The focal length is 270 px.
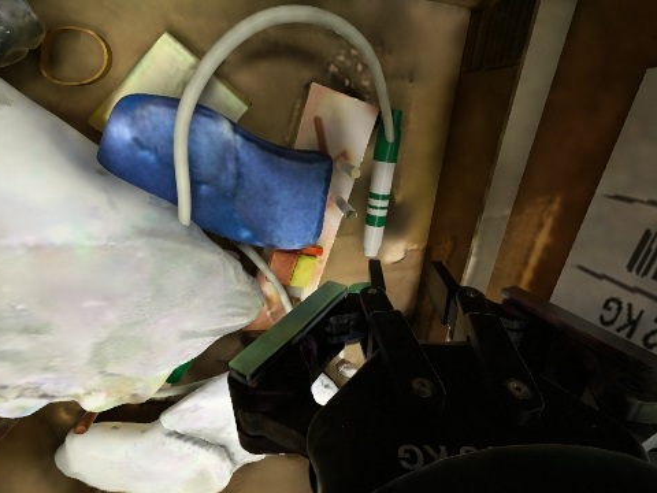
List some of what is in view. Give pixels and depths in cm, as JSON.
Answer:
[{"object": "green marker", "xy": [381, 167], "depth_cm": 20.9}, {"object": "blue sponge", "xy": [233, 196], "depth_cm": 17.0}, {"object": "rubber band", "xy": [45, 62], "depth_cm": 16.5}]

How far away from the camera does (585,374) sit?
0.305 ft

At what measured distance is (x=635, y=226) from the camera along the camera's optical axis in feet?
0.33

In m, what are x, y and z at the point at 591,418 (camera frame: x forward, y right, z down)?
(0.065, 0.070, 0.045)

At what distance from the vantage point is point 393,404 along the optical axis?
2.85 inches

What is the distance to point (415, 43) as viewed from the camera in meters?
0.19

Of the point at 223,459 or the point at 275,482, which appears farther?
the point at 275,482

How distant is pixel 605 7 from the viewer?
109 millimetres

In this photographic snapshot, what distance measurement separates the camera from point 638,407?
6.7 cm

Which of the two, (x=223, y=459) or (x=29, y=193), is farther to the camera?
(x=223, y=459)

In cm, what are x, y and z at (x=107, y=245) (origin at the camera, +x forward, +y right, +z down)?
(14.2, -10.4, 0.0)

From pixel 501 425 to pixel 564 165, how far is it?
134 mm

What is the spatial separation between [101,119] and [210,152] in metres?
0.07

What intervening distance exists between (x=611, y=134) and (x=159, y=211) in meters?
0.23

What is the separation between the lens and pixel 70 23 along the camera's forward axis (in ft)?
0.53

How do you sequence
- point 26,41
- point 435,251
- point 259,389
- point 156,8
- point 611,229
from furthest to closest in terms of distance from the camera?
point 435,251 → point 156,8 → point 26,41 → point 611,229 → point 259,389

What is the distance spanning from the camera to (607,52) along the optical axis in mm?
109

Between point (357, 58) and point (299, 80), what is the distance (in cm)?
4.5
